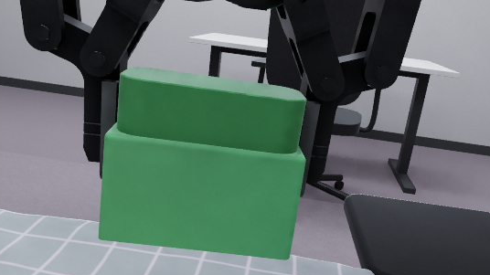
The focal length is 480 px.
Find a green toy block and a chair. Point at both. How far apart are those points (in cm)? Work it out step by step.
Green toy block: at (220, 144), depth ≈ 15.0 cm
Chair: at (431, 242), depth ≈ 108.3 cm
Difference in the image plane ≈ 45.8 cm
Depth difference = 108.3 − 15.0 = 93.3 cm
Distance = √(difference in the image plane² + depth difference²) = √(45.8² + 93.3²) = 103.9 cm
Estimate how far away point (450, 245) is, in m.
1.08
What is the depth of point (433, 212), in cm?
126.4
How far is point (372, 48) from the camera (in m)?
0.16
